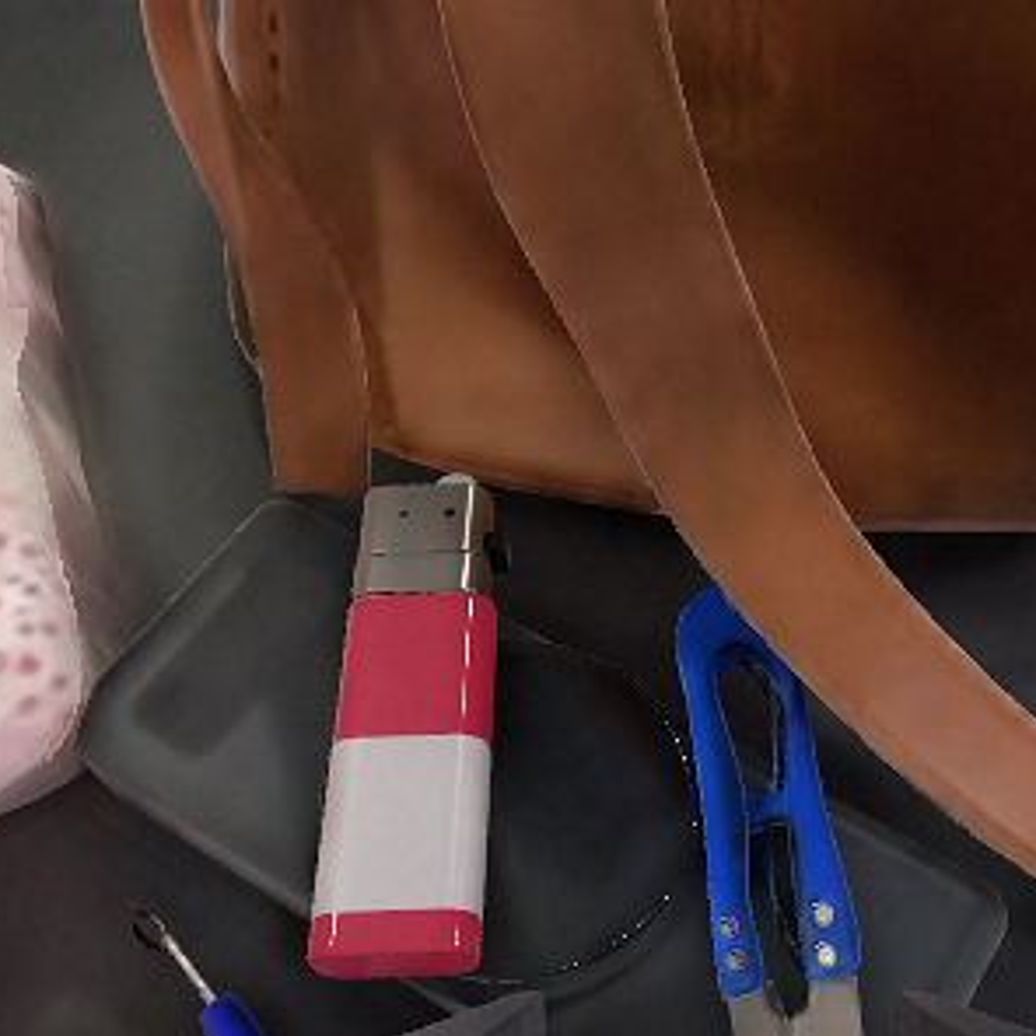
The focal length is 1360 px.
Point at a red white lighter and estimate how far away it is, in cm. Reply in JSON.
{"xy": [432, 894], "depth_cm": 18.6}
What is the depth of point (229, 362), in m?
0.291
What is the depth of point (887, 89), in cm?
16.3
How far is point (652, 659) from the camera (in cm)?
25.1
